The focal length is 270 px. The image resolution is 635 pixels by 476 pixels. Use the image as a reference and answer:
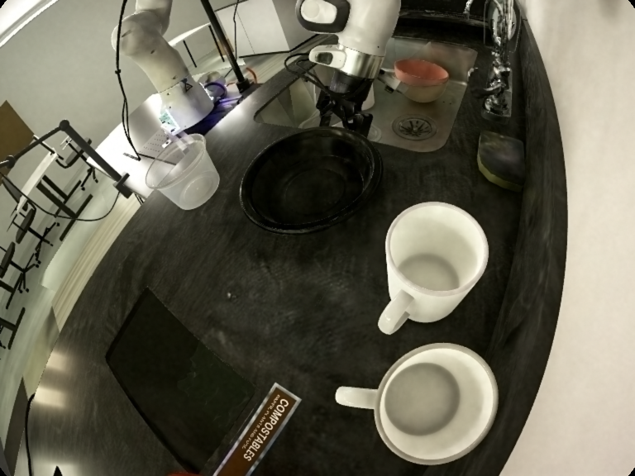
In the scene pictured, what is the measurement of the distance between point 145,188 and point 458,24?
3.526 feet

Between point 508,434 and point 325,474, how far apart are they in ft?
0.556

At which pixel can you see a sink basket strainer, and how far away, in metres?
[420, 125], 0.623 metres

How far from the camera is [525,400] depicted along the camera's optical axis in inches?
4.01

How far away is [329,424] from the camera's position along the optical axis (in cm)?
20.8

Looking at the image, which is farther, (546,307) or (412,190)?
(412,190)

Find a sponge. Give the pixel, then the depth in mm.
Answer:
(508, 167), 280 mm

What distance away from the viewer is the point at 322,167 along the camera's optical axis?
37.8 cm

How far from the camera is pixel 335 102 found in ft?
1.609

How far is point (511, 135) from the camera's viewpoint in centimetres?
33.1

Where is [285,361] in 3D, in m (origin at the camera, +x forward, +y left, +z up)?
(0.250, 0.032, -0.124)

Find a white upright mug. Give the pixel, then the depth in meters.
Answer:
[436, 402], 0.190 meters

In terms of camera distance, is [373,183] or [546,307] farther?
[373,183]

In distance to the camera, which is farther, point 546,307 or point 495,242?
point 495,242

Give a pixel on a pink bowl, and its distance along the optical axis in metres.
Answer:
[428, 69], 0.629 metres

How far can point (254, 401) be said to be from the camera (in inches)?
9.19

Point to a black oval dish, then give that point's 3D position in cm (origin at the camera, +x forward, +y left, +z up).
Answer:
[327,170], at (36.8, -1.4, 9.4)

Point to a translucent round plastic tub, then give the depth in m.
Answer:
[179,166], 0.422 m

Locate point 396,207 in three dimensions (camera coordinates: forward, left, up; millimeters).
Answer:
(314, -95, 37)

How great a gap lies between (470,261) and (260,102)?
54.2 cm

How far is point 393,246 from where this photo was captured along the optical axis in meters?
0.213

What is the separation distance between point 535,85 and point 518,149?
0.429ft

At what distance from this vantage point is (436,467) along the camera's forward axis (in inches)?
5.79
